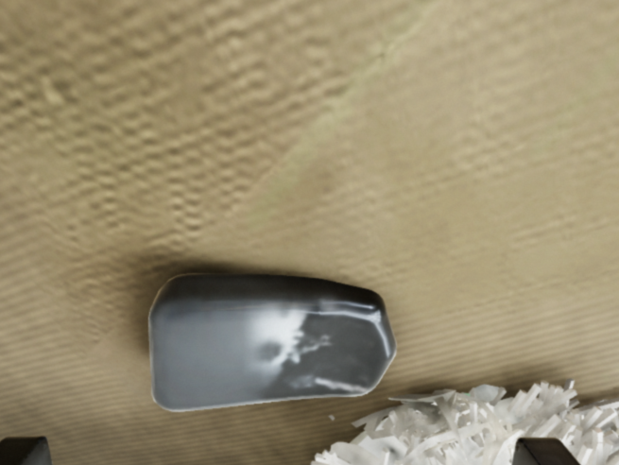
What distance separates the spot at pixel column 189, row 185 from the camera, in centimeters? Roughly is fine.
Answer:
Approximately 9cm
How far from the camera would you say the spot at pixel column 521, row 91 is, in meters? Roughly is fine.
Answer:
Approximately 0.08m
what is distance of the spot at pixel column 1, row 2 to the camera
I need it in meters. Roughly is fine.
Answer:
Approximately 0.07m
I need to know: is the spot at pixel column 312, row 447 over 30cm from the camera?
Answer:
Nope
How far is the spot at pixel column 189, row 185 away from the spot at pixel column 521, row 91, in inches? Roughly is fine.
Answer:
Approximately 3in
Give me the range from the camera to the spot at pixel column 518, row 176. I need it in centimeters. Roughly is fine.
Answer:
Approximately 9cm
